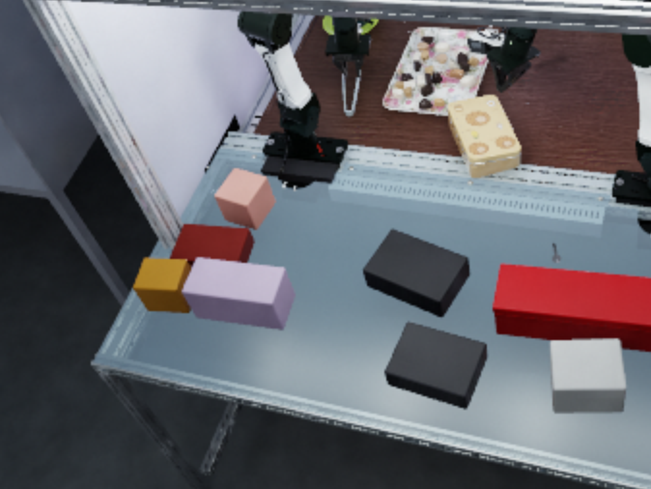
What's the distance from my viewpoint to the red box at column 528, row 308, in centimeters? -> 159 cm.
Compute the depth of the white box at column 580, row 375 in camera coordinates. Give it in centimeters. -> 150 cm.
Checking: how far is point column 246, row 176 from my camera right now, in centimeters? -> 195 cm.
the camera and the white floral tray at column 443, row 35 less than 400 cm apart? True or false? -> True.
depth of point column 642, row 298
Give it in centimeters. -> 156 cm.
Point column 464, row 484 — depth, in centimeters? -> 231 cm.
